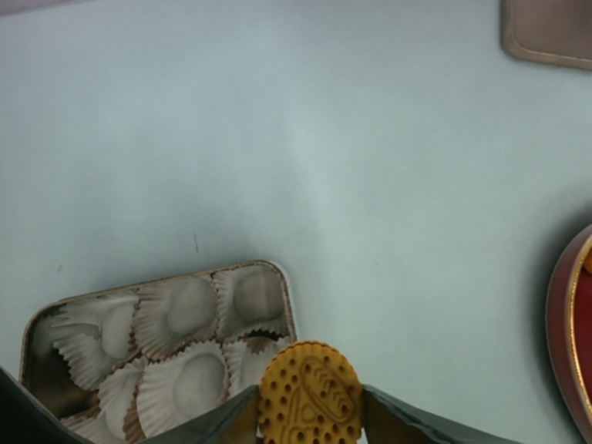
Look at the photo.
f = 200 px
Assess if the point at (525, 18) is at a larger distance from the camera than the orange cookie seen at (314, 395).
yes
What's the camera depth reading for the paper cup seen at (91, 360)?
about 17.8 cm
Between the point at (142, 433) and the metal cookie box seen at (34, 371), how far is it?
about 9.1 cm
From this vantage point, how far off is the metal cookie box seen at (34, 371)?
about 14.4 cm
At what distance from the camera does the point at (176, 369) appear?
about 18.5 cm
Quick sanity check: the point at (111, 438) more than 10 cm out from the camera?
yes
